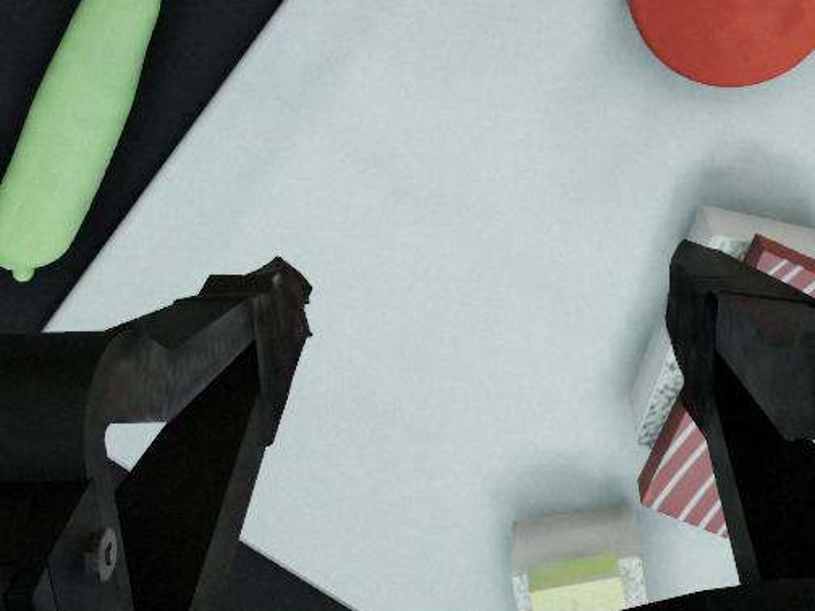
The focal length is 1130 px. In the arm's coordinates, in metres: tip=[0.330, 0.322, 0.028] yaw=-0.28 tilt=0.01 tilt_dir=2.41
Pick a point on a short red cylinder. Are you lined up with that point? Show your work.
Short red cylinder: at (755, 8)
Going straight down, the gripper lands at: (502, 118)
Error right in the image ≈ 0.060 m
Error up in the image ≈ 0.032 m
Image right, in the arm's axes = (cos(yaw), sin(yaw)) = (cos(-0.28), sin(-0.28)) = (0.961, -0.276)
Image up, in the arm's axes = (-sin(yaw), cos(yaw)) = (0.276, 0.961)
Move = error right × image right + error up × image up = 0.060 × (0.961, -0.276) + 0.032 × (0.276, 0.961) = (0.066, 0.014) m
New position = tip + move = (0.330, 0.322) + (0.066, 0.014) = (0.396, 0.336) m
Length of the move = √(0.066² + 0.014²) = 0.067 m
Lined up (within 0.02 m)? 0.067 ≥ 0.02, so no
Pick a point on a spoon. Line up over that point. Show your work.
Spoon: at (46, 196)
Going straight down, the gripper lands at: (502, 118)
Error right in the image ≈ -0.115 m
Error up in the image ≈ -0.016 m
Image right, in the arm's axes = (cos(yaw), sin(yaw)) = (cos(-0.28), sin(-0.28)) = (0.961, -0.276)
Image up, in the arm's axes = (-sin(yaw), cos(yaw)) = (0.276, 0.961)
Move = error right × image right + error up × image up = -0.115 × (0.961, -0.276) + (-0.016) × (0.276, 0.961) = (-0.115, 0.016) m
New position = tip + move = (0.330, 0.322) + (-0.115, 0.016) = (0.215, 0.338) m
Length of the move = √((-0.115)² + 0.016²) = 0.116 m
Lined up before moving (within 0.02 m)? 0.116 ≥ 0.02, so no
